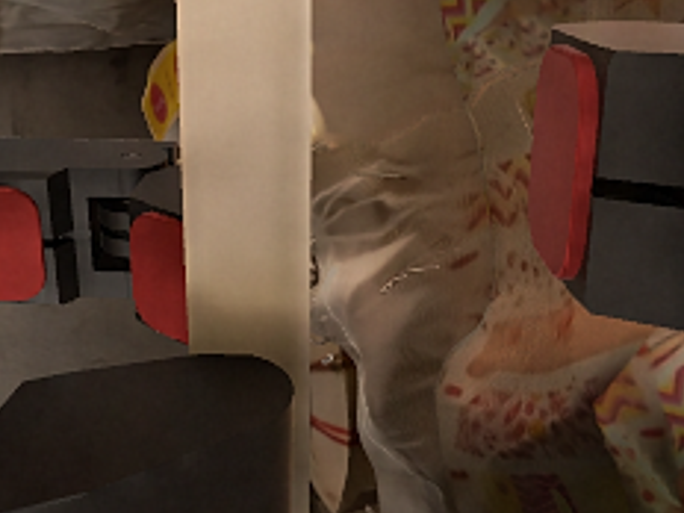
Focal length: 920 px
Check whether the point at column 676, row 464 lies at a greater depth than the point at column 131, row 7.
=> No.
How far apart, point to point, are the point at column 57, row 505 and the point at column 549, row 255, in mm? Reply in plain English.
=> Straight-line distance, the point at column 57, row 505 to the point at column 549, row 255: 84 mm.
Taking 100 mm as the threshold, is the point at column 190, row 414 beyond it from the camera?
=> Yes.
distance from camera to the point at column 597, row 54, in mm? Reply in plain English.
=> The distance between the lens and the point at column 597, row 54 is 133 mm.
